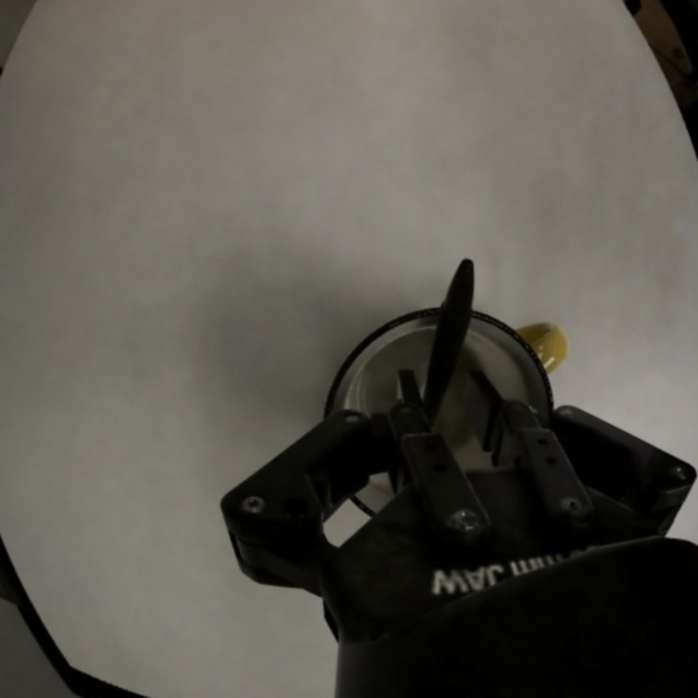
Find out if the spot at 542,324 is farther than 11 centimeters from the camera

yep

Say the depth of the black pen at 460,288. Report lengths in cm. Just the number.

11.3

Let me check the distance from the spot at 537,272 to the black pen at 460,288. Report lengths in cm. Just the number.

14.0

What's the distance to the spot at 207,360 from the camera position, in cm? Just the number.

22.8

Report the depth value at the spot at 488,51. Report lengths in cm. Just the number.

20.6

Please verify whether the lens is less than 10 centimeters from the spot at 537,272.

nope

